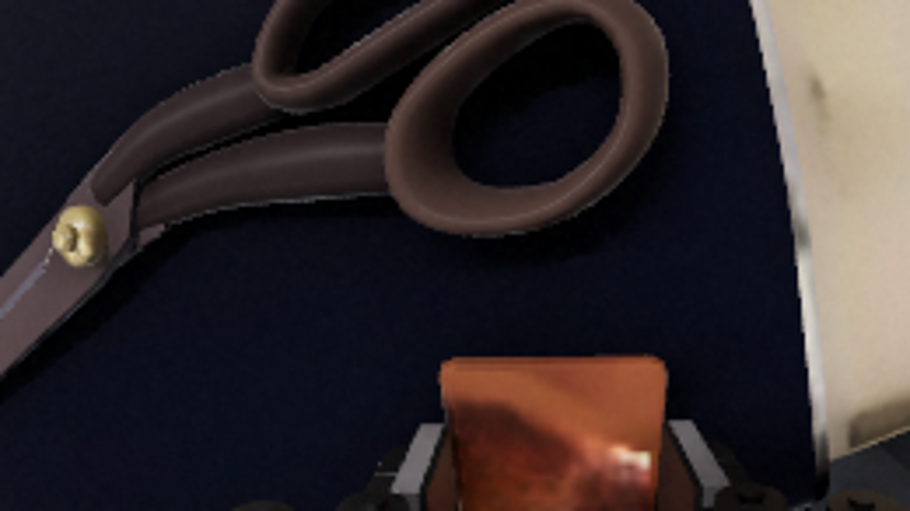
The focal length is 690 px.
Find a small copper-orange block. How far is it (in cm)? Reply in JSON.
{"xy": [589, 432], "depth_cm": 14.7}
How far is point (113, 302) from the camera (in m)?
0.163
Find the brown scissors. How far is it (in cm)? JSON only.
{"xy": [54, 281], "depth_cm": 15.0}
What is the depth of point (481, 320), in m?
0.167
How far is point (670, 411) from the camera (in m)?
0.172
